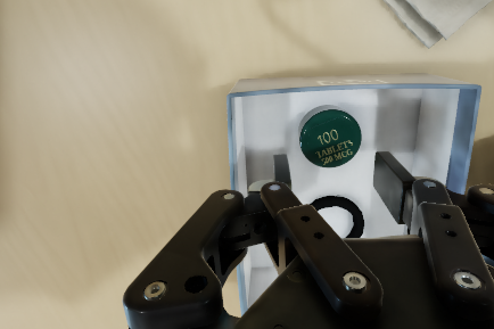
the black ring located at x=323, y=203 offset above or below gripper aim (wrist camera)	Down 45 millimetres
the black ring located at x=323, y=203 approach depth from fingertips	37 millimetres
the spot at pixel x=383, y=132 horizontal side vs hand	Right
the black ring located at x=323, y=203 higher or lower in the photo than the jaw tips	Lower
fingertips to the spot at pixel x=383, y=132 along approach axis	46 millimetres
